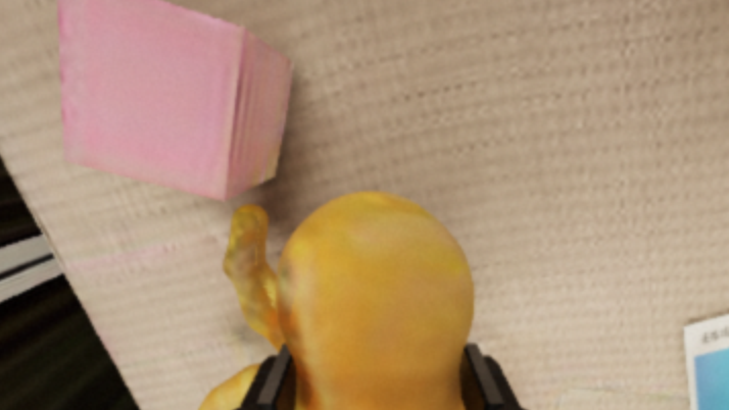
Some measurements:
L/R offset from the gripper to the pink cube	Left 98mm
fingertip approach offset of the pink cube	20mm
